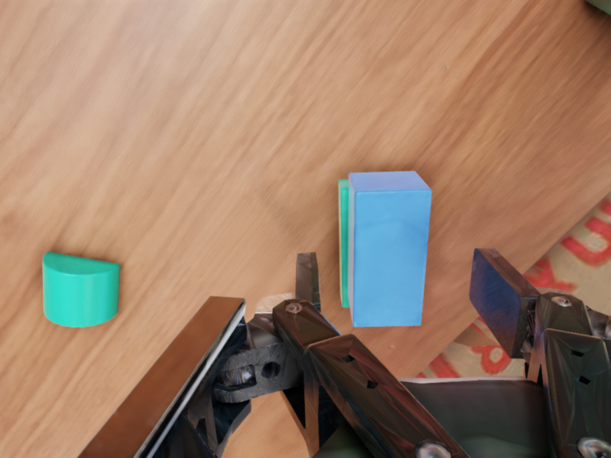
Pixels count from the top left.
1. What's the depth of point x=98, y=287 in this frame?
~21.6 cm
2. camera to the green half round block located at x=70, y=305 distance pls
~21.4 cm
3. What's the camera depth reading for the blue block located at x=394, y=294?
~18.3 cm
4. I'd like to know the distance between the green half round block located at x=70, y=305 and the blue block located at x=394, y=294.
~15.2 cm
